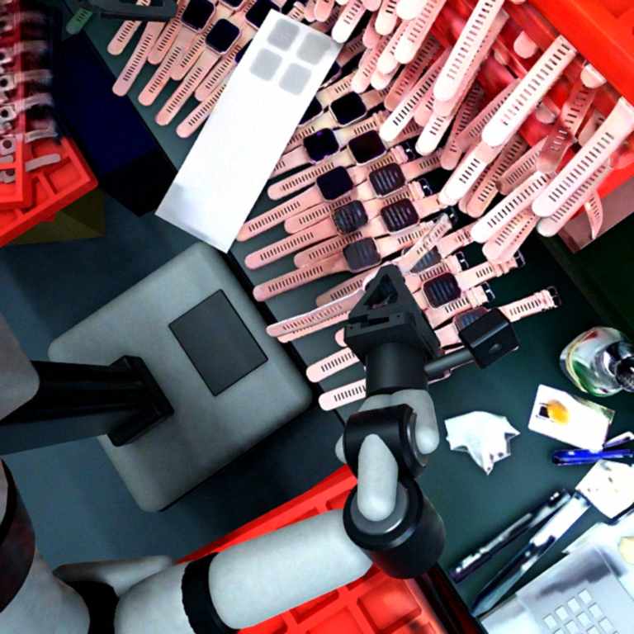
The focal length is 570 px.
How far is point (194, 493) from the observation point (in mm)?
1471

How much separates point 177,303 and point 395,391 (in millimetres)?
919

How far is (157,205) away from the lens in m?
1.552

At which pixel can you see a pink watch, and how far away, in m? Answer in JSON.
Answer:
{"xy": [273, 331], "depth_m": 0.633}

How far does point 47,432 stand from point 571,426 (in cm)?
73.8

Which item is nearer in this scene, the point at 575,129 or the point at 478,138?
the point at 575,129

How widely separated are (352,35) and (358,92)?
0.520 feet

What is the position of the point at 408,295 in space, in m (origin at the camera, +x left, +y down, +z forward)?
(-0.083, -0.019, 0.522)

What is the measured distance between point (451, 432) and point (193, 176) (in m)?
0.457

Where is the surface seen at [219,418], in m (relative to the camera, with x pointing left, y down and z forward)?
(0.220, 0.227, 1.284)

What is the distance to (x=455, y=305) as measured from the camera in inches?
27.55

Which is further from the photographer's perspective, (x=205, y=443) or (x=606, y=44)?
(x=205, y=443)

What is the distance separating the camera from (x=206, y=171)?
0.740 metres

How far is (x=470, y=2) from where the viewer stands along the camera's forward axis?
53.0 centimetres

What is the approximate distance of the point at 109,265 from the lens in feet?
5.113

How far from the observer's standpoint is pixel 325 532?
42.8 centimetres

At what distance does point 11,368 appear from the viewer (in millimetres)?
536

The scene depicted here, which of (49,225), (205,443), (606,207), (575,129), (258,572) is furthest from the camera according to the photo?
(49,225)
